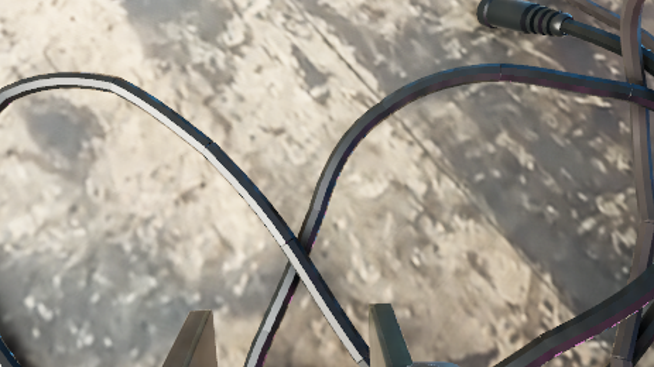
To aim at point (479, 14), where should the TCP go, across and up or down? Roughly is fine. Right by 12 centimetres, up by 11 centimetres
Left or right: which way must the jaws travel to line up with point (50, 13)? Left
Are the gripper and the black cable located at (288, 246) aligned to within 2 centimetres? Yes or no? Yes
Report point (50, 13)'s offset above or below the gripper's aim line in the gripper's frame. Roughly is fine. Up by 11 centimetres
What side-to-side motion aligns the claw with point (174, 235)? Roughly is fine. Left by 6 centimetres
What is the depth value of the black cable located at (288, 246)? Roughly is fine. Roughly 22 centimetres
